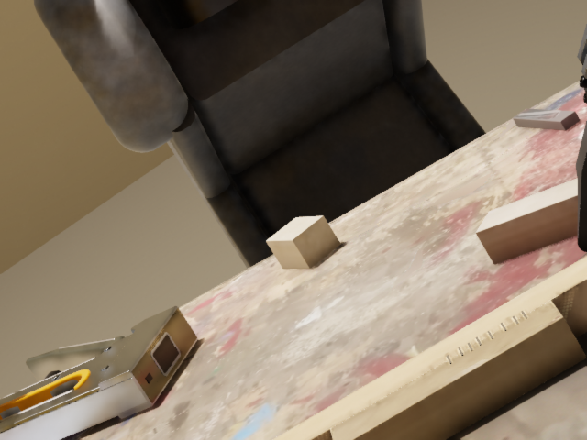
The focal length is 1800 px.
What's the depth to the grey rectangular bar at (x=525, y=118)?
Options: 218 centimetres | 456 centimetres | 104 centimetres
104 centimetres
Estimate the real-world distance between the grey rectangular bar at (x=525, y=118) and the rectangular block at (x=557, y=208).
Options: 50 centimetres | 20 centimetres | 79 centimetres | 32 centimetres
20 centimetres
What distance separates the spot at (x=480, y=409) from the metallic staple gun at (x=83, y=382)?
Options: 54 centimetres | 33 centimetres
33 centimetres
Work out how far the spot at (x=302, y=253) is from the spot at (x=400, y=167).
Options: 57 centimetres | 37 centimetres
37 centimetres
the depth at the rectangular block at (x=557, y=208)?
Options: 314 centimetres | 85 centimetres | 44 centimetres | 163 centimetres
85 centimetres
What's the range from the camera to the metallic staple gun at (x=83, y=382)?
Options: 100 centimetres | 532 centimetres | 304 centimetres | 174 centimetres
100 centimetres
